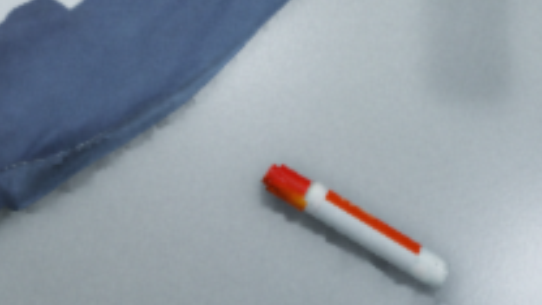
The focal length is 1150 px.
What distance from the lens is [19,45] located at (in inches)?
27.56

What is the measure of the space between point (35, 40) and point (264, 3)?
0.139 metres

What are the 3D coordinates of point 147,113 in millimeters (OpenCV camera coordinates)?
(-71, -22, 683)

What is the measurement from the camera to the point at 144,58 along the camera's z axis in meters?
0.704

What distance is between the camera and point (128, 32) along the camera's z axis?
2.330 ft

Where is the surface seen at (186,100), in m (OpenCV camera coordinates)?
(-0.050, -0.031, 0.694)

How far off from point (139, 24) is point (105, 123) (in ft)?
0.221

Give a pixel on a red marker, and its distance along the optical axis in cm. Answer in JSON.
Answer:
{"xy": [426, 264], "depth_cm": 65.6}

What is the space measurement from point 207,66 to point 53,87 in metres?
0.090

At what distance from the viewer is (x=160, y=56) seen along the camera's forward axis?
70.6 cm

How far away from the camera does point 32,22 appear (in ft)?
2.311

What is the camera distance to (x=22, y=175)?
0.660m

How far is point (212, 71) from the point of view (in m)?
0.702

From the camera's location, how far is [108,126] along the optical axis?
68.7cm
